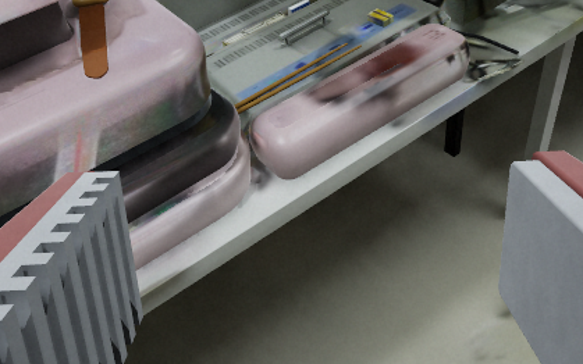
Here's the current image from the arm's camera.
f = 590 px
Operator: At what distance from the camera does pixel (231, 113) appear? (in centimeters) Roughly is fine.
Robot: around 69 centimeters
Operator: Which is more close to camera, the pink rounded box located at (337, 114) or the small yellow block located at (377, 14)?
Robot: the pink rounded box
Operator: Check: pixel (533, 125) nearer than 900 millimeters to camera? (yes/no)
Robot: no
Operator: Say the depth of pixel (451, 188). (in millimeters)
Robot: around 1627 millimeters
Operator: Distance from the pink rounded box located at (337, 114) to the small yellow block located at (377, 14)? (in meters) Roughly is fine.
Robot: around 0.23 meters
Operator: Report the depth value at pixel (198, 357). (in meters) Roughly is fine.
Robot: around 1.35 meters
